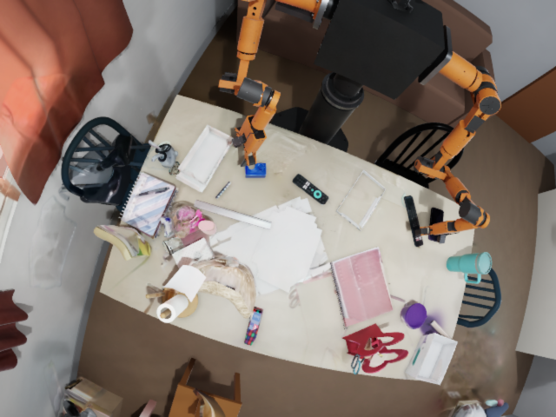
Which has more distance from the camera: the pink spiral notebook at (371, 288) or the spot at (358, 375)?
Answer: spot at (358, 375)
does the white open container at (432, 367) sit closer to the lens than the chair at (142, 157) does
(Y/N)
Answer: Y.
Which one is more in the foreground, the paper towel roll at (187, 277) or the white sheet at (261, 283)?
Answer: paper towel roll
